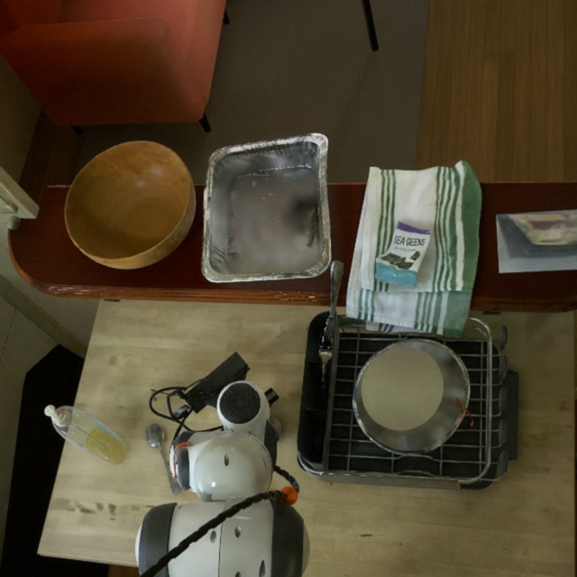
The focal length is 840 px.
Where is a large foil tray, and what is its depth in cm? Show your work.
Pixel: (297, 241)
Edges: (202, 210), (329, 206)
Size in the image = sqrt((329 - 202)**2 + (210 - 206)**2) = 127 px
Actual size ~ 26.8 cm
Depth = focal length * actual size / size in the image = 840 * 26.8 / 127 = 177.3 cm
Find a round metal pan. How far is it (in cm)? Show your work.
Pixel: (427, 395)
Edges: (352, 402), (469, 391)
Size in the image = sqrt((469 - 352)**2 + (402 - 391)**2) = 118 px
Actual size ~ 22.9 cm
Depth = focal length * actual size / size in the image = 840 * 22.9 / 118 = 163.0 cm
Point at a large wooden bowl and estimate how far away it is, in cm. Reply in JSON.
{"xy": [141, 226], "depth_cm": 182.3}
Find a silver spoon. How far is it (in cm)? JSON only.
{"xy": [156, 435], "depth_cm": 178.0}
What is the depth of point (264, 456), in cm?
115.7
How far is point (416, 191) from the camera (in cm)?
170.5
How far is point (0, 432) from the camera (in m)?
2.27
